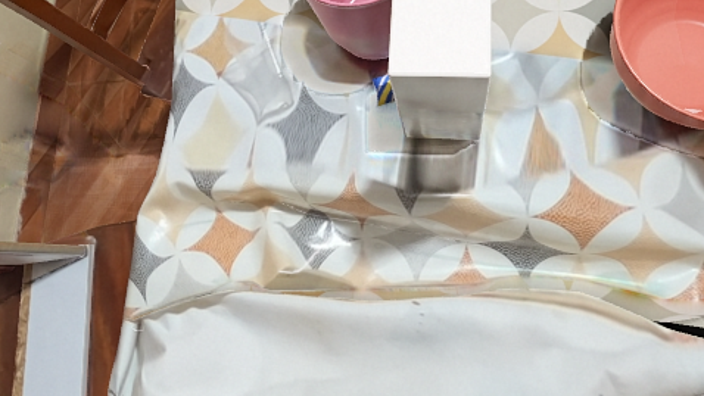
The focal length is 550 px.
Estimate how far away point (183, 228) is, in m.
0.537
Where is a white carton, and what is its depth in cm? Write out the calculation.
Position in the image: (423, 44)
Edge pixels: (388, 63), (490, 63)
Size in the image = 490 − 388 = 102 px
Real size ≈ 7.2 cm
Distance from the camera = focal length × real size ÷ size in the image = 550 × 7.2 ÷ 102 = 38.8 cm
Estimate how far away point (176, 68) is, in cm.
62.6
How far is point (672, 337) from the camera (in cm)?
42.5
